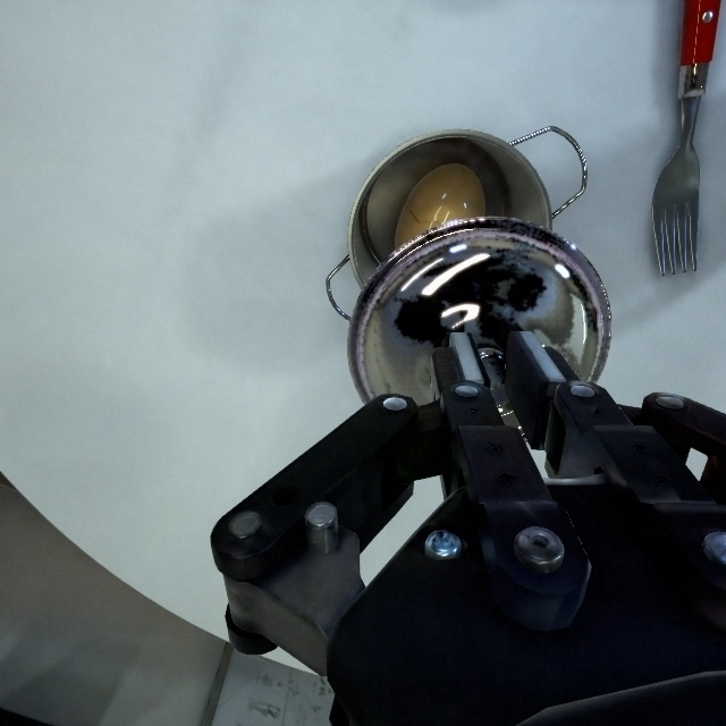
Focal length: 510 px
Give me the in-plane correction for aiming the gripper at the utensil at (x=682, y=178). Give it in cm. Use signs: + is right and up.
Answer:
[13.4, 4.0]
What advance is still needed to bring the fingertips level with the utensil? Give it in cm.
Answer:
15.5
